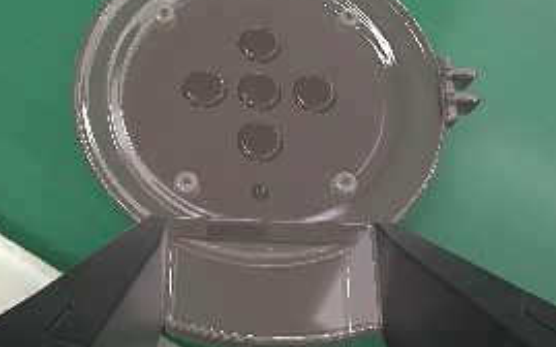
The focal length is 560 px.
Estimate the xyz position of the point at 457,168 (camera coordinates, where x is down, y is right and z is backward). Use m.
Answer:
(-0.001, 0.045, -0.150)

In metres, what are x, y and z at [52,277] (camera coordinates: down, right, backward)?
(0.021, -0.045, -0.106)

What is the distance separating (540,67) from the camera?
0.547 feet

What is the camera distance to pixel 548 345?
6.7 centimetres

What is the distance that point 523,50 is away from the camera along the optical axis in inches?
6.62

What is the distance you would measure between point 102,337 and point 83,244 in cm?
6.9

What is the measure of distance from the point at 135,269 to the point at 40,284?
3.8 cm

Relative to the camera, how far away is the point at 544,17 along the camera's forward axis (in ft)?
0.57

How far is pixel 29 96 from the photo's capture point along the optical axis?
14.0cm

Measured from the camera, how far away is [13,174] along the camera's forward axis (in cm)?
13.1

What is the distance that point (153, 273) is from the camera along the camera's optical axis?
89mm

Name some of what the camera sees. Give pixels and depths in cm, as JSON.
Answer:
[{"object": "round plastic housing", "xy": [302, 89], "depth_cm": 14.1}]

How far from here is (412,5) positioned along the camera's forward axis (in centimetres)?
16.9
